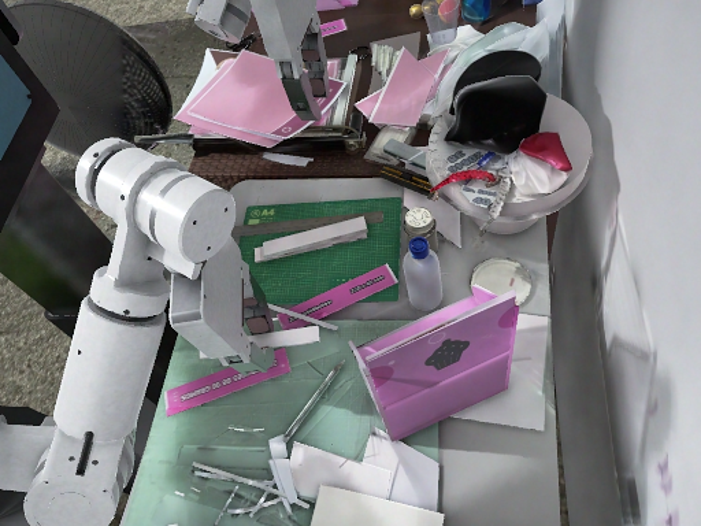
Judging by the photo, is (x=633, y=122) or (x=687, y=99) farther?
(x=633, y=122)

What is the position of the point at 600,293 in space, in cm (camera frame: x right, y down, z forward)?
(43.3, 5.3, 102.6)

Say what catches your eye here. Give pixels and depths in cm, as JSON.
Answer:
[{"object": "green cutting mat", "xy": [311, 270], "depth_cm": 105.3}, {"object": "silver craft knife", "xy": [311, 402], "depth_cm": 90.2}]

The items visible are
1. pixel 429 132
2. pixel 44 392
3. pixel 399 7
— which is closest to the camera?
pixel 429 132

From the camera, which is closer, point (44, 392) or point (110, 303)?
point (110, 303)

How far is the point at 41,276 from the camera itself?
0.966m

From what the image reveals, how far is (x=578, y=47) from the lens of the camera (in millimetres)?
1178

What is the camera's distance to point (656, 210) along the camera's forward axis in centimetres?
70.3

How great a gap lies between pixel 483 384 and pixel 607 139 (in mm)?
452

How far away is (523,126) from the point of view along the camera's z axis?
2.742ft

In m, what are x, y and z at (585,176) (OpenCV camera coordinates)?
(0.359, -0.133, 0.905)

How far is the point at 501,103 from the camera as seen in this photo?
2.767 feet

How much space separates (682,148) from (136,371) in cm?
58.2

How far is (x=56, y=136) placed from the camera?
1.495 m

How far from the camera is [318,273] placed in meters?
1.047

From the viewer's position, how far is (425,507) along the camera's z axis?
31.23 inches

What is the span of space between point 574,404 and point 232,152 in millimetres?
950

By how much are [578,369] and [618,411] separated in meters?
0.353
